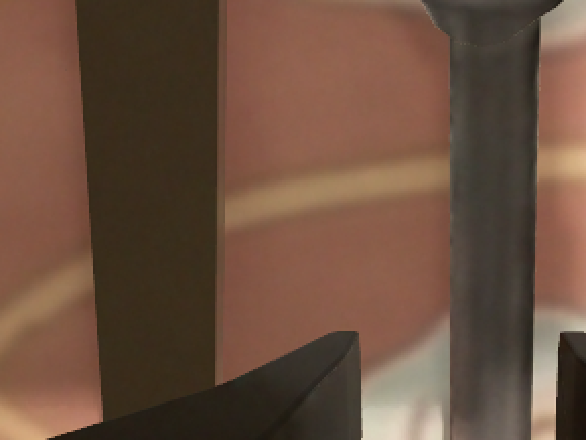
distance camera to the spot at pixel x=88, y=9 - 14.0 cm
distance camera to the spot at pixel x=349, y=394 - 11.7 cm
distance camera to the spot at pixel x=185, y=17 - 13.9 cm
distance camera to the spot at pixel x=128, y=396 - 15.8 cm
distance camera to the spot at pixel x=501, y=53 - 13.8 cm
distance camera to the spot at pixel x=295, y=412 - 8.8 cm
